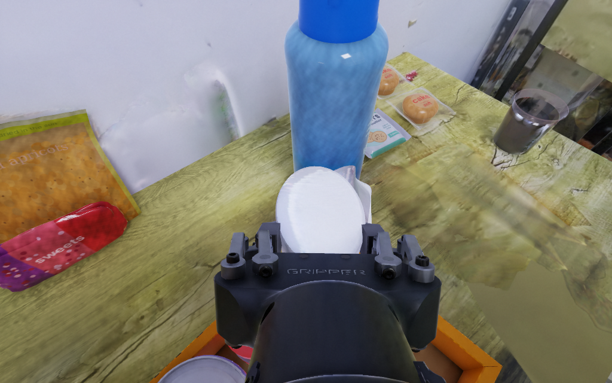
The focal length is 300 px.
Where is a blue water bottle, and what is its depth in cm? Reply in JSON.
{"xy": [322, 134], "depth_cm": 34.1}
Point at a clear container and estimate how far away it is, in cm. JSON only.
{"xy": [525, 131], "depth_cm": 48.0}
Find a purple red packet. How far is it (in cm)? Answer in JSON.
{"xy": [93, 233], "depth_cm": 39.8}
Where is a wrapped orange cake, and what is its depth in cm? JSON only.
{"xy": [416, 102], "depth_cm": 54.9}
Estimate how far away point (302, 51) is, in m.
0.28
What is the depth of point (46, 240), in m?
0.36
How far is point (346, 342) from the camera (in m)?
0.07
